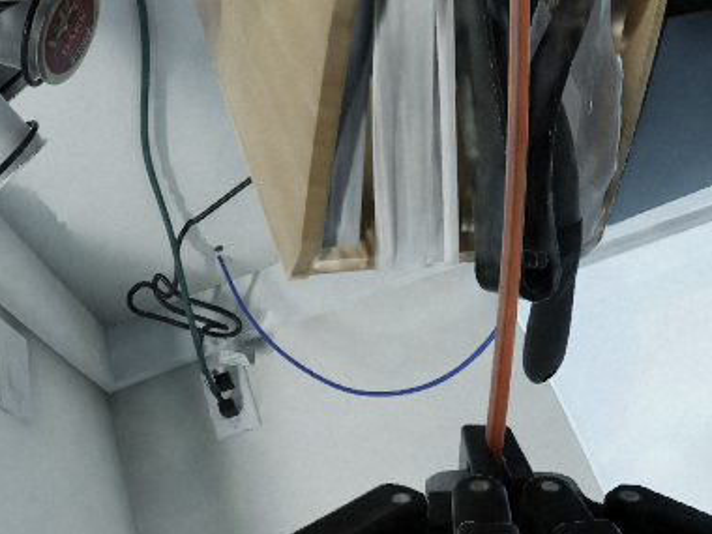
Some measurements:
- depth of pixel <409, 100> (m): 0.20
- distance camera to the wrapped utensils at <416, 130> (m): 0.21
- lens-to-black utensils at <491, 141> distance (m): 0.21
- closest to lens, pixel <94, 355> or pixel <109, 533>: pixel <109, 533>
- viewer distance to pixel <486, 223> (m): 0.22
- camera depth of pixel <51, 529> (m): 0.49
- shallower of pixel <360, 340> and pixel <246, 115>: pixel <246, 115>
